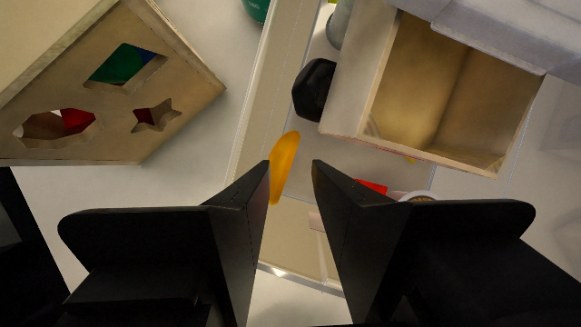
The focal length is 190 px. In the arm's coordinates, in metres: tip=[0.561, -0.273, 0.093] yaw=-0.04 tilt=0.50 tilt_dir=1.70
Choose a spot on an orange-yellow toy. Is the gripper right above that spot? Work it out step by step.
Orange-yellow toy: at (290, 139)
Where the gripper would land: (294, 165)
Error right in the image ~ -0.001 m
Error up in the image ~ 0.022 m
Image right, in the arm's axes = (cos(yaw), sin(yaw)) = (cos(-0.04), sin(-0.04)) = (0.999, -0.040)
Image up, in the arm's axes = (-sin(yaw), cos(yaw)) = (0.040, 0.999)
Move = error right * image right + error up * image up = -0.001 * (0.999, -0.040) + 0.022 * (0.040, 0.999) = (0.000, 0.022) m
Target = tip + move = (0.561, -0.273) + (0.000, 0.022) = (0.561, -0.251) m
Length of the move = sqrt(0.000**2 + 0.022**2) = 0.022 m
Lined up (within 0.02 m)? 0.022 >= 0.02, so no
